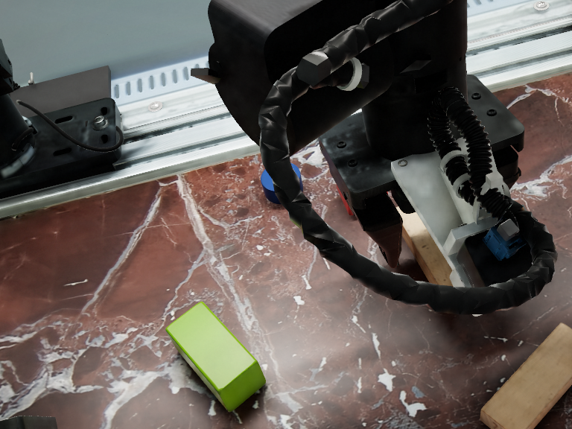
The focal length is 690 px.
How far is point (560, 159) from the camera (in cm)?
50.6
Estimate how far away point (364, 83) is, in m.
0.274
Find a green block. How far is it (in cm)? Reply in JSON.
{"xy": [199, 334], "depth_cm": 42.9}
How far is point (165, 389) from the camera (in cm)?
44.2
